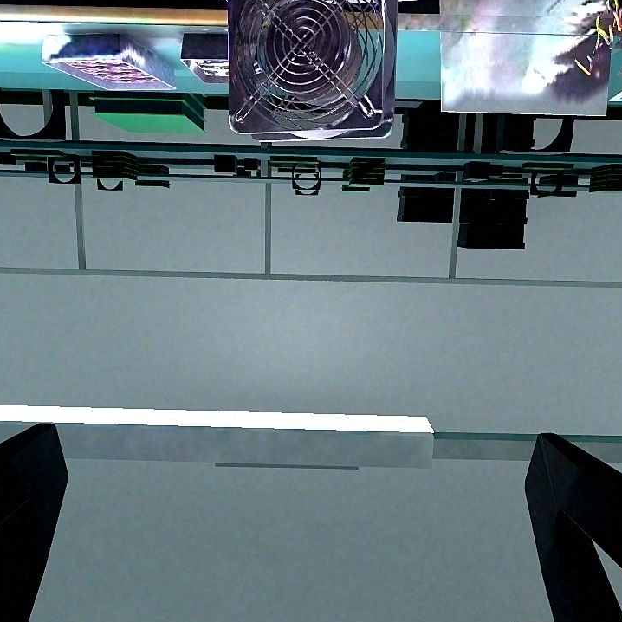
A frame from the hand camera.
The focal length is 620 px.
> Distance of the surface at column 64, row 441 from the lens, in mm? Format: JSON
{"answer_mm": 878}
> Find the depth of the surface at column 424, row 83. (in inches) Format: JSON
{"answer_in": 45.3}
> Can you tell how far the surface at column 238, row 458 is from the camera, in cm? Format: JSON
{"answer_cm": 87.7}
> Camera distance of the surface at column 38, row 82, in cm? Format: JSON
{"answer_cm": 123.3}
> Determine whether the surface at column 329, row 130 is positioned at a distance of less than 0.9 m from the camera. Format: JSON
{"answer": true}
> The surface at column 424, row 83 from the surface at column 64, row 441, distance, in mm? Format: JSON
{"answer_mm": 856}
